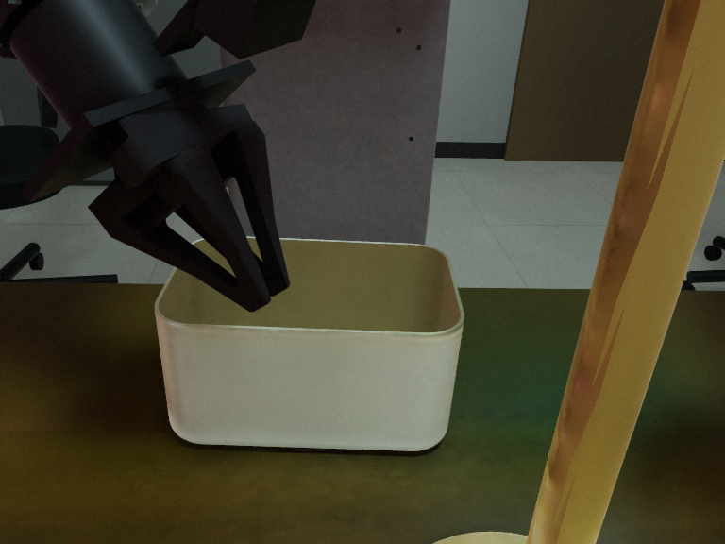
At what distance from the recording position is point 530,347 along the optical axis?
0.473m

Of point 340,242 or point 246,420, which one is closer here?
point 246,420

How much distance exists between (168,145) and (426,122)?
32.8cm

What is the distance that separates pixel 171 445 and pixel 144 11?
49.6 cm

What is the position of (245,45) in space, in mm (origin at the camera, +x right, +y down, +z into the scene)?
(-41, -80, 224)

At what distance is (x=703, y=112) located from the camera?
138 millimetres

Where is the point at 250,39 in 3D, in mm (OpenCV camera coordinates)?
(-40, -82, 224)

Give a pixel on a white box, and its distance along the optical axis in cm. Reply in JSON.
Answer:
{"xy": [396, 325], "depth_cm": 44.8}

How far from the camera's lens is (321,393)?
1.132ft

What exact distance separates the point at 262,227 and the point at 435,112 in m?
0.292

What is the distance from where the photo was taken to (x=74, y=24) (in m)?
0.258

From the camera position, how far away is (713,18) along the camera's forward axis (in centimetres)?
12.9

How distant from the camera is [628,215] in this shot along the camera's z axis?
156mm

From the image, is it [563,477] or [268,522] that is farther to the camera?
[268,522]

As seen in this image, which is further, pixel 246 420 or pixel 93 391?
pixel 93 391

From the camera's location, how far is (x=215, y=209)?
266 mm

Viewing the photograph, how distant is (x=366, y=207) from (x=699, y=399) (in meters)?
0.307

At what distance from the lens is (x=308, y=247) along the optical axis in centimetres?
41.8
